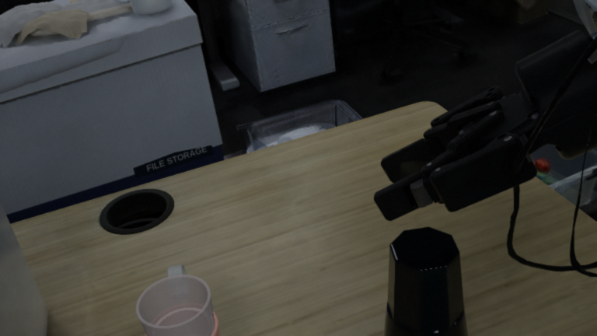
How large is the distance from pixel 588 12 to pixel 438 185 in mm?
165

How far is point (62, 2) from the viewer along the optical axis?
1.253 metres

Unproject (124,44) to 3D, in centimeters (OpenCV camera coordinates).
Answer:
(-27.2, -19.3, 105.3)

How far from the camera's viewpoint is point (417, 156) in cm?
51.8

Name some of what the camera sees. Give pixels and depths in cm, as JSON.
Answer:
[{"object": "translucent mug", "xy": [163, 312], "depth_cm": 58.7}, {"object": "black cup", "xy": [413, 290], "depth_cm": 51.7}]

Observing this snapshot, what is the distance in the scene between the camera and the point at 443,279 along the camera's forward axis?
1.671 feet

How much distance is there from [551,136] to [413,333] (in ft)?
0.654

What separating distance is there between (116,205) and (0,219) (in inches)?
10.03

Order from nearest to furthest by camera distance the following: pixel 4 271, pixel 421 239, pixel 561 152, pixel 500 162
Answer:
pixel 500 162 < pixel 561 152 < pixel 421 239 < pixel 4 271

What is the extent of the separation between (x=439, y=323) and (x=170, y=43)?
2.349 ft

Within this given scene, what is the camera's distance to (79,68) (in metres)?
1.038

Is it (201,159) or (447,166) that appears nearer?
(447,166)

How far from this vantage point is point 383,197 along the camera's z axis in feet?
1.500

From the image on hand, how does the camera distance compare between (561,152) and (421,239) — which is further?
(421,239)

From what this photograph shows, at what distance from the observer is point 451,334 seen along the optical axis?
53.7 centimetres

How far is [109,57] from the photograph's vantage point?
3.448 feet

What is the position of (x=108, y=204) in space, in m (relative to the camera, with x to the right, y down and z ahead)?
(-0.244, 0.046, 0.864)

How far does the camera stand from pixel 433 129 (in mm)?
512
